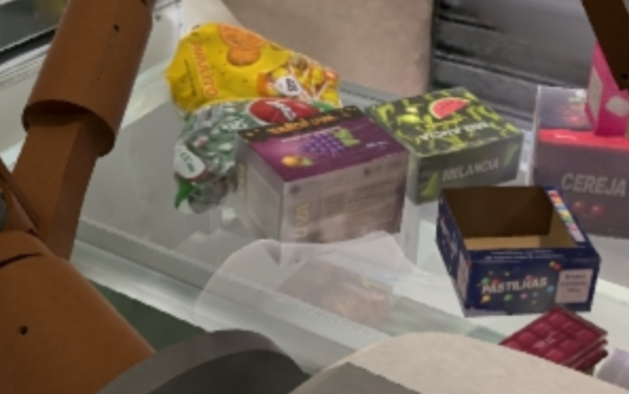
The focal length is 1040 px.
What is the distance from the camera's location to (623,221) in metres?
1.041

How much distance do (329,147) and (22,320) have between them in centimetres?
54.2

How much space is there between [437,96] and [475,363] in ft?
2.585

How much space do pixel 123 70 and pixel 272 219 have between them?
0.976 feet

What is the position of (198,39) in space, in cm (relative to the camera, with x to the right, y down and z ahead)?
(-13.3, -18.1, 117.7)

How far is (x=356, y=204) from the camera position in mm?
1002

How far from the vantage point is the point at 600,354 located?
88.9 cm

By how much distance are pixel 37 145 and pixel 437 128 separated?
1.768 feet

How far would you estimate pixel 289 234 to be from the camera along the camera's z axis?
0.978 metres

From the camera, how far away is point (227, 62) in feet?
3.917

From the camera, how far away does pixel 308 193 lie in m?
0.964

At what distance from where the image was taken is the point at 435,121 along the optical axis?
3.722 ft

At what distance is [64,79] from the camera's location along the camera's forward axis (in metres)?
0.699

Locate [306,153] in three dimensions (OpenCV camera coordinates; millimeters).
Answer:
(-8, -42, 992)
